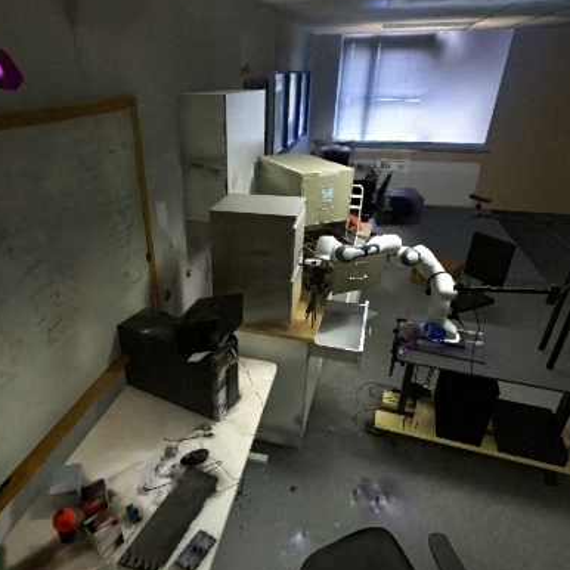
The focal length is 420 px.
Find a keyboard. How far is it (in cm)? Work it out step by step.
Position in the image: (136, 557)
Endpoints: (137, 569), (208, 473)
Size in the image = sqrt((208 - 137)^2 + (569 - 473)^2) = 119 px
Physical size ≈ 44.5 cm
Distance from the camera = focal length * physical size / size in the image = 420 * 44.5 / 119 = 157.1 cm
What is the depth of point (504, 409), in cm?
285.3
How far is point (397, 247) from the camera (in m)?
2.363
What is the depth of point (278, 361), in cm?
255.8
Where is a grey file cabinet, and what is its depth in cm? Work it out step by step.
Position in the image: (259, 254)
Endpoints: (251, 324), (258, 195)
Size in the image = sqrt((258 - 251)^2 + (324 - 195)^2) = 129 px
Physical size ≈ 76.2 cm
Distance from the camera = focal length * physical size / size in the image = 420 * 76.2 / 129 = 248.1 cm
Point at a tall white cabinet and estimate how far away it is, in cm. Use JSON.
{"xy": [254, 110], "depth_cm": 302.7}
